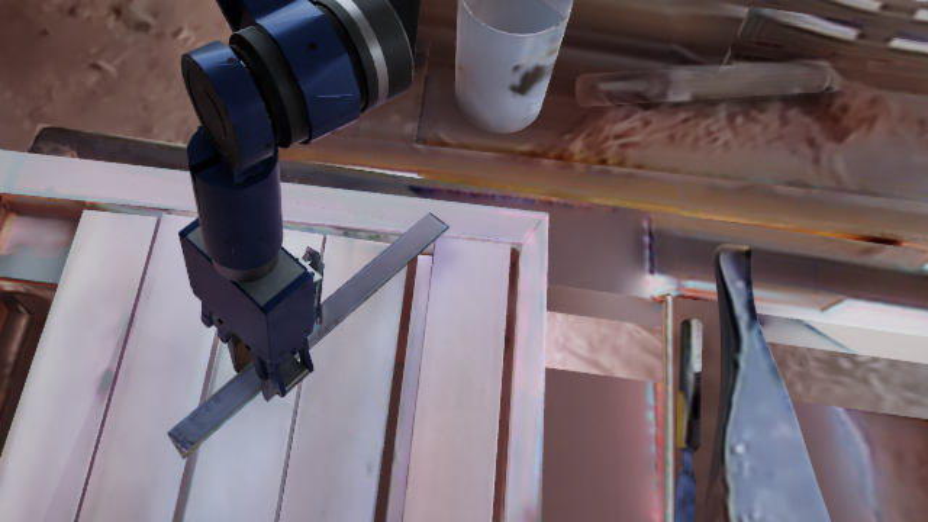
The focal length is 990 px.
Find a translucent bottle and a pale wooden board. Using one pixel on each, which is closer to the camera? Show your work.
Translucent bottle: pixel (737, 81), depth ≈ 128.4 cm
Pale wooden board: pixel (467, 434), depth ≈ 79.5 cm
Compare the depths: 79.5 < 128.4
Answer: pale wooden board
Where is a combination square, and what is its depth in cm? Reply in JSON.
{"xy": [328, 311], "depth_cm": 81.8}
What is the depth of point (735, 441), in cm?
90.4
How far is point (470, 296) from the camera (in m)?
0.860
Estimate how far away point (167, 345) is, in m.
0.837
